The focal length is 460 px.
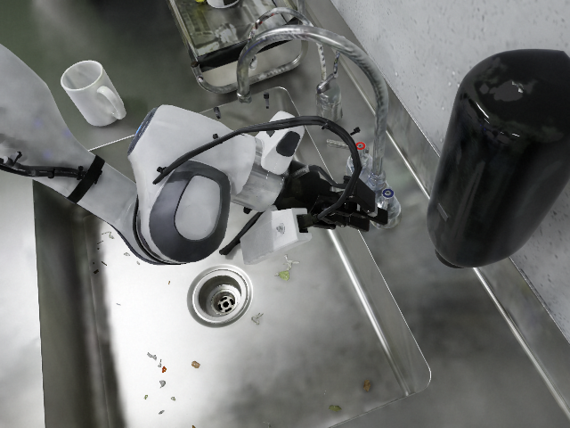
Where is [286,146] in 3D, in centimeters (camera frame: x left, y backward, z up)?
(-0.2, -54.9, 8.1)

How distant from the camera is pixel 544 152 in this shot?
0.343 meters

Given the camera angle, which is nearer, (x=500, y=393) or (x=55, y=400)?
(x=500, y=393)

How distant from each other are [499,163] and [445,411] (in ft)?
1.240

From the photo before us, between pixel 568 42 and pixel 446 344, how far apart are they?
41.5 cm

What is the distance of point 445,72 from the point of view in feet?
1.907

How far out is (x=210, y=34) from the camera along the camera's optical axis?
96.4cm

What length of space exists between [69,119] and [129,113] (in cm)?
13.4

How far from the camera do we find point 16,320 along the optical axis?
2.418 feet

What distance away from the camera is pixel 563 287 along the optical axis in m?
0.501

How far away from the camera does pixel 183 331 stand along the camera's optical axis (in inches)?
34.32

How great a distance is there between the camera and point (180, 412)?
0.793m

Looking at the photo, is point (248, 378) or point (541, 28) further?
point (248, 378)

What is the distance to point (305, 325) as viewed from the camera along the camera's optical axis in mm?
846

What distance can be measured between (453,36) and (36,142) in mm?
478

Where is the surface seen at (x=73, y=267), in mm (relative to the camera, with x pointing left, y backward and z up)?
(433, -935, -109)

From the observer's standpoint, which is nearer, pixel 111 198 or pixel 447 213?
pixel 447 213
